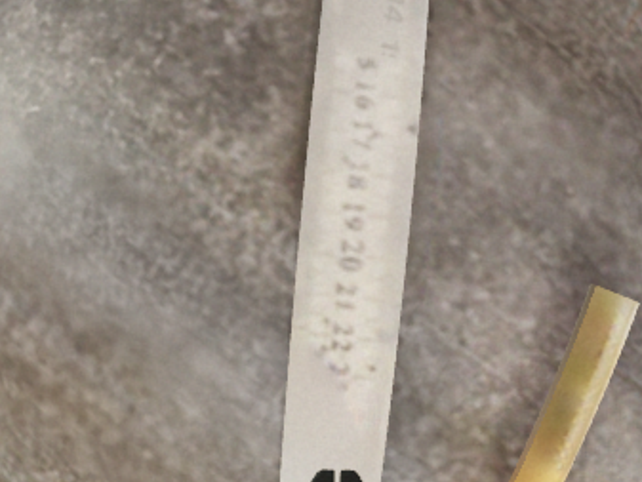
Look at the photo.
Q: What's the depth to the yellowish short stick @ column 583, row 383 in meters? Answer in JSON.
A: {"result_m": 0.132}
Q: What's the depth to point column 364, row 111 in meters? Answer in JSON.
A: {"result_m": 0.144}
Q: What's the depth to point column 317, row 197 in meters? Answer in JSON.
A: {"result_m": 0.145}
Q: What's the depth to point column 595, row 305 in meters? Answer in JSON.
A: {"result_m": 0.134}
Q: What's the depth to point column 334, row 107 in meters? Answer in JSON.
A: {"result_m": 0.144}
